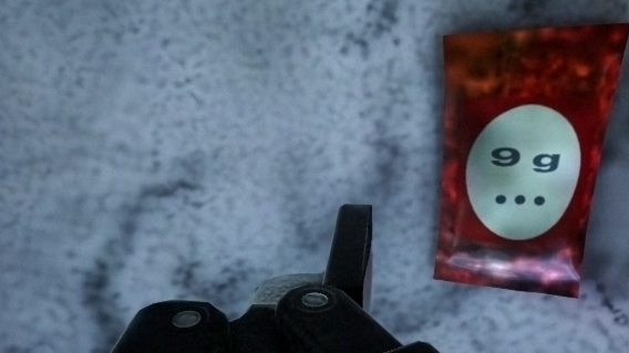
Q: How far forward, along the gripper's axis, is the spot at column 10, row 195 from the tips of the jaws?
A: 0.8 cm
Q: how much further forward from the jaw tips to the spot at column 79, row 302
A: 1.1 cm
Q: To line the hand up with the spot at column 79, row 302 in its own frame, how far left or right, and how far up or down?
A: left: 10.9 cm and down: 2.5 cm
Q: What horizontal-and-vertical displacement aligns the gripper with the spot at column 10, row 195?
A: left: 12.1 cm and up: 0.5 cm
